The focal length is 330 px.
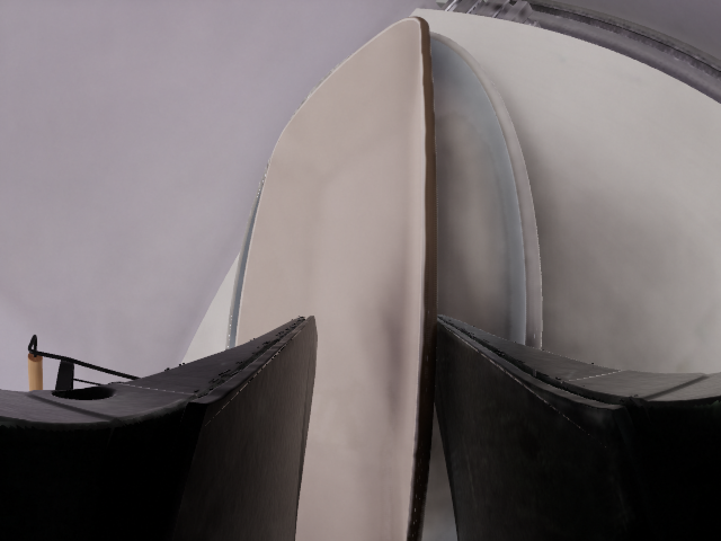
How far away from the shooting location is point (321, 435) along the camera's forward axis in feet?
0.493

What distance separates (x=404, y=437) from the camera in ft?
0.334

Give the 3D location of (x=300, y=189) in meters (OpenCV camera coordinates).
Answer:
(-0.040, -0.054, 0.217)

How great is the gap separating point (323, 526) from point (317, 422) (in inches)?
2.20

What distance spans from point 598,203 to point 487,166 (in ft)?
0.161

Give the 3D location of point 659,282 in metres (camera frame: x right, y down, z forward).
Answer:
(0.101, 0.004, 0.081)

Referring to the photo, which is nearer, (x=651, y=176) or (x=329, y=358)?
(x=651, y=176)

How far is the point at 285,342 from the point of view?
2.55 inches

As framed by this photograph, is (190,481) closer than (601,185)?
Yes

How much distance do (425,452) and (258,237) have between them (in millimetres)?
176

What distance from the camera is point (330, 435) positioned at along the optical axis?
0.145 meters

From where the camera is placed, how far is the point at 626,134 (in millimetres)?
97

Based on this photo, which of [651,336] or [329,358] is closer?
[651,336]

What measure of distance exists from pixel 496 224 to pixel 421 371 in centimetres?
7.1

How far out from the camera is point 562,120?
0.120 metres

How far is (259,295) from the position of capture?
0.201m

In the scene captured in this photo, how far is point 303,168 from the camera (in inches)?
8.66
